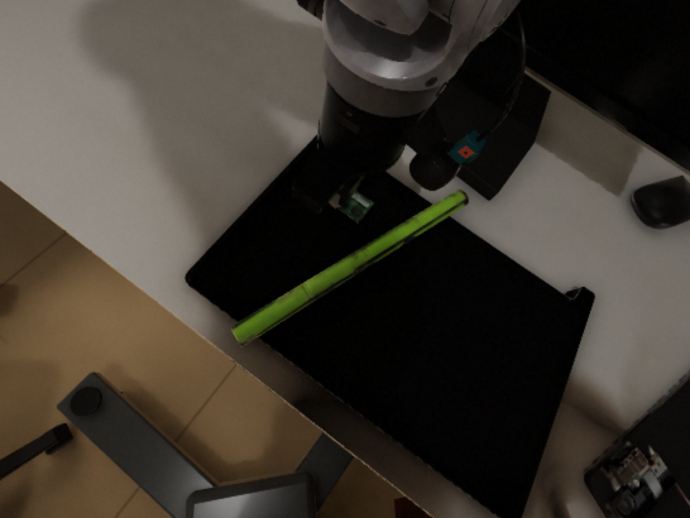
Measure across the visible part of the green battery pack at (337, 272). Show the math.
Physical span ≈ 26.3 cm
Endpoints: (235, 337), (466, 193)
Span in pixels = sqrt((466 - 235)^2 + (337 - 193)^2) = 272 px
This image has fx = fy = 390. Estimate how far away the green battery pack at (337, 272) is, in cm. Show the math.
Depth = focal length * physical span / span in pixels = 390 * 26.3 / 272 = 37.7 cm
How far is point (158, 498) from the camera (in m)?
0.786
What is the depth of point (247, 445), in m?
0.960
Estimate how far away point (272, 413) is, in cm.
99.9
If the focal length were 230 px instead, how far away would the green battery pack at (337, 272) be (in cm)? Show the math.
Depth = focal length * physical span / span in pixels = 230 * 26.3 / 272 = 22.2 cm
